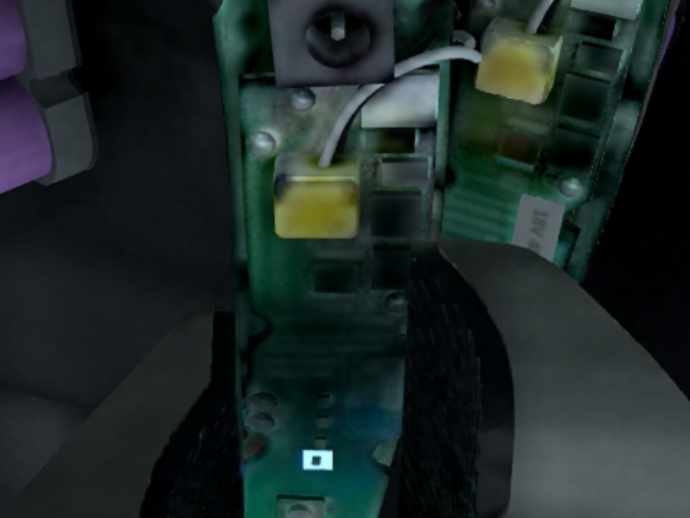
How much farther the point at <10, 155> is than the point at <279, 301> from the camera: 76mm.
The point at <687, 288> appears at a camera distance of 202mm.
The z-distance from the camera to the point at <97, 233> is 255mm.
